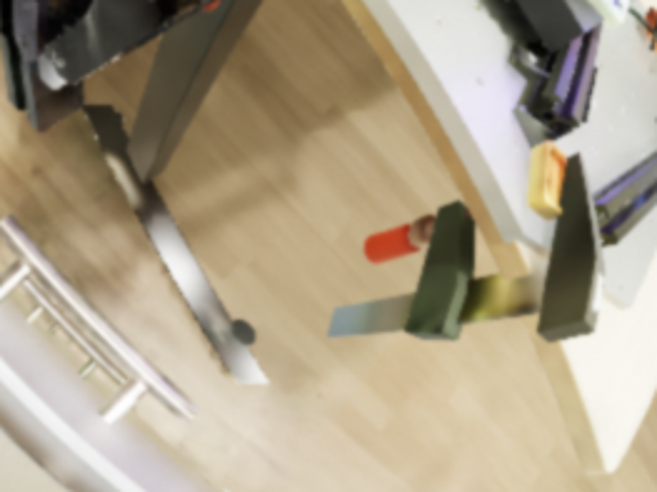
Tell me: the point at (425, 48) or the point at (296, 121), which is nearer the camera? the point at (425, 48)
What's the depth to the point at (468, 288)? 0.280 m
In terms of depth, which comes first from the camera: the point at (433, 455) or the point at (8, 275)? the point at (8, 275)
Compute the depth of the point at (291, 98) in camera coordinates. 1.215 m
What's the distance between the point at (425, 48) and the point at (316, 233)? 0.963 m
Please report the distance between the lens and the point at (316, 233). 1.180 m
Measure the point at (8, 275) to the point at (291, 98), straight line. 1.110 m
